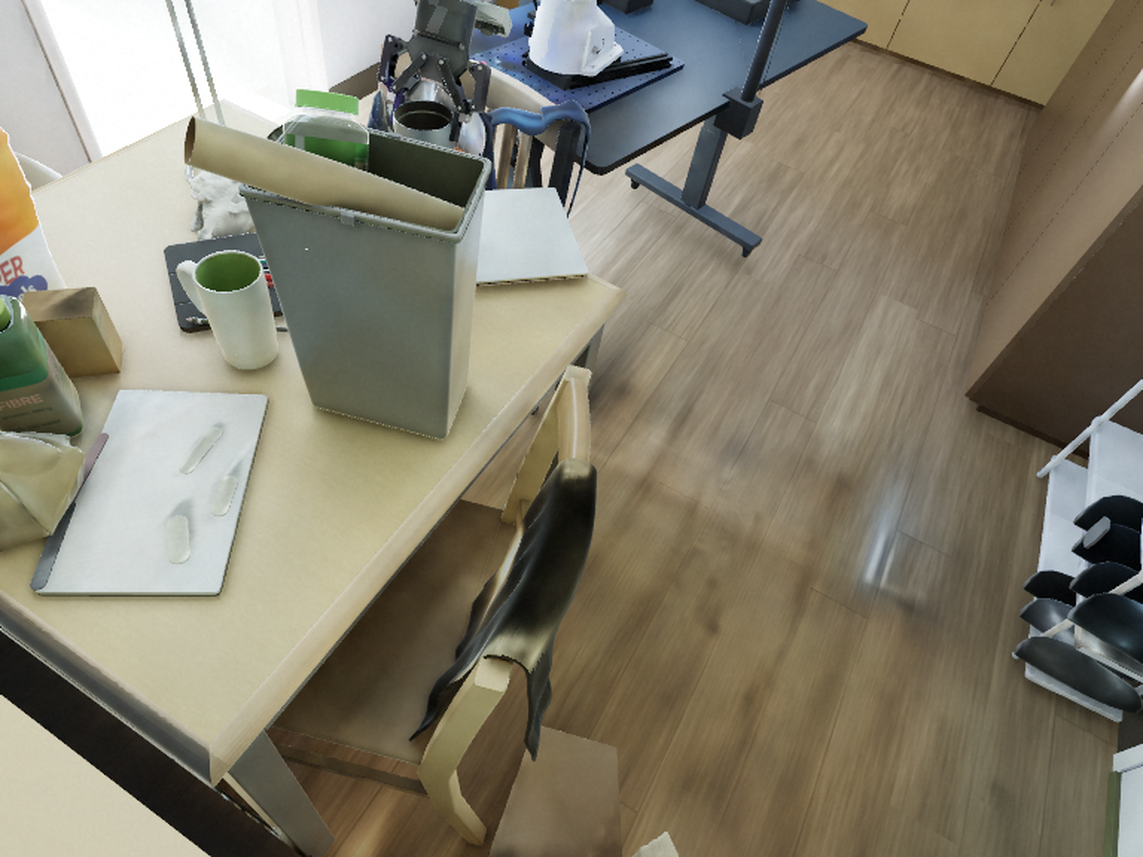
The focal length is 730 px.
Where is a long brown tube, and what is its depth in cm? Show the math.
Location: (320, 189)
Edge pixels: (313, 204), (328, 159)
Span in the image = √((328 − 313)² + (204 − 159)²) = 47 px
Real span ≈ 4.7 cm
Depth = focal length × real span ÷ span in the image = 730 × 4.7 ÷ 47 = 73.0 cm
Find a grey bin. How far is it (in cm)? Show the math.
Location: (343, 292)
Edge pixels: (268, 268), (474, 290)
Span in the image = √((474 − 268)² + (290 − 268)²) = 207 px
Real span ≈ 22.8 cm
Depth = focal length × real span ÷ span in the image = 730 × 22.8 ÷ 207 = 80.4 cm
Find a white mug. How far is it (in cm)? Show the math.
Location: (234, 328)
Edge pixels: (214, 253), (247, 368)
Span in the image = √((247 − 214)² + (368 − 253)²) = 120 px
Real span ≈ 16.0 cm
Depth = focal length × real span ÷ span in the image = 730 × 16.0 ÷ 120 = 97.3 cm
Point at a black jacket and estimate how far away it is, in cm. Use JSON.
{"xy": [535, 609], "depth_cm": 75.2}
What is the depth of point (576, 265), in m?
1.241
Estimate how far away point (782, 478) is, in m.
2.032
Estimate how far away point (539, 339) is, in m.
1.148
